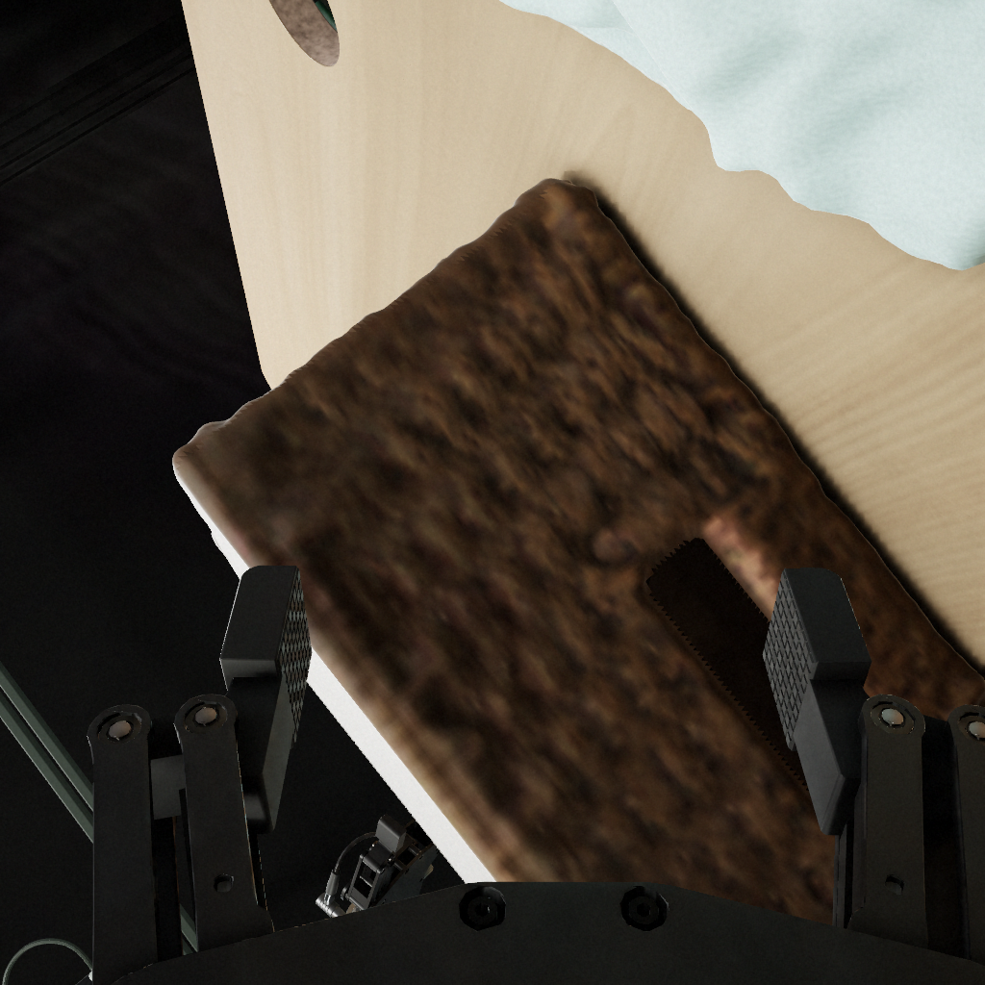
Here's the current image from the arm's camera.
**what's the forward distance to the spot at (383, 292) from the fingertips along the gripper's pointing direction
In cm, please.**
Around 31.0cm.

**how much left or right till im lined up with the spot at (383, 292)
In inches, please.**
Left: 2.2in.

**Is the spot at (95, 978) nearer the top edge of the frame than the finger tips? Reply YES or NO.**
NO.

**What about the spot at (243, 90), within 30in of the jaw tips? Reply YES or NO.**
YES.

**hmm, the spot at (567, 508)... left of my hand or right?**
Right.

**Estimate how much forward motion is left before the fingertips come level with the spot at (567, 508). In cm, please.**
Around 8.4cm.

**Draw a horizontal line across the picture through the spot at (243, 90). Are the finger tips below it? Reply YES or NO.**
YES.

